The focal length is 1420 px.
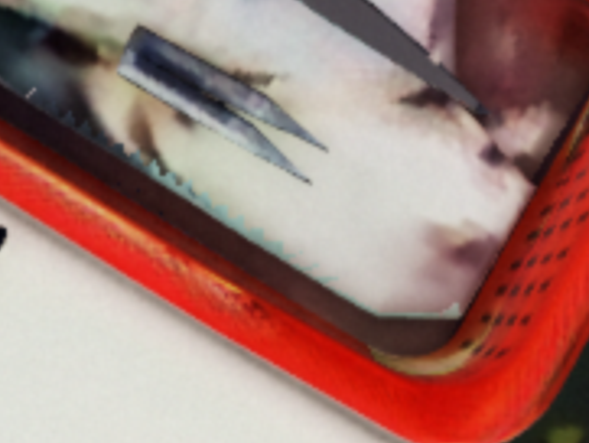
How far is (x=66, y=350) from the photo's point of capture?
56.2cm

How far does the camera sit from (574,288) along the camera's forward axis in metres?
0.54

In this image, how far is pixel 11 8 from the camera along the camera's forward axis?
0.67 metres

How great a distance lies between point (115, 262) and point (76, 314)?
0.03m

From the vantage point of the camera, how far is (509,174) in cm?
63.0

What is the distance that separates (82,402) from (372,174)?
0.17 m

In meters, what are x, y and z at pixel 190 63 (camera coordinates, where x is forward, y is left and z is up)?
(0.646, 0.045, 0.070)

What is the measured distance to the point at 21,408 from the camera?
0.56 meters

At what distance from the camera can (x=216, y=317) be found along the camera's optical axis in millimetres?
549

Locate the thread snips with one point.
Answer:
(151,53)

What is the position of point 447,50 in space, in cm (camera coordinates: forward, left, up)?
(65.2, -7.0, 7.9)

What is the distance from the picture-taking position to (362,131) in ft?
2.10

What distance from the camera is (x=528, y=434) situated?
4.306ft
